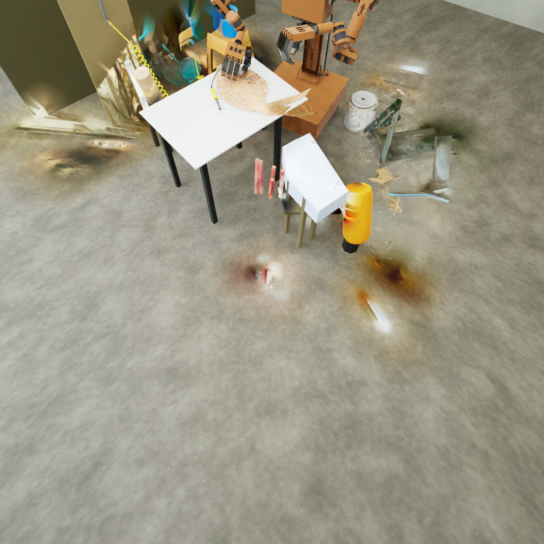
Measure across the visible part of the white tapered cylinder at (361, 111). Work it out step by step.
Physical span: about 23.9 cm
Edge pixels: (346, 108), (374, 115)
Span in pixels = sqrt((374 - 346)^2 + (115 - 108)^2) = 29 px
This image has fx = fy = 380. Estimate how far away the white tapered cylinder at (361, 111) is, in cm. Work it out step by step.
Depth = focal length * physical span / span in pixels = 380 * 23.9 / 29 = 313.2 cm
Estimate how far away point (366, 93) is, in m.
3.148
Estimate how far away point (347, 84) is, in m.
3.134
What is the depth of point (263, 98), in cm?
244.2
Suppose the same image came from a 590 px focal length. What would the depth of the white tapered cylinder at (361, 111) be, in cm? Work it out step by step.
Depth = focal length * physical span / span in pixels = 590 * 23.9 / 29 = 486.2 cm
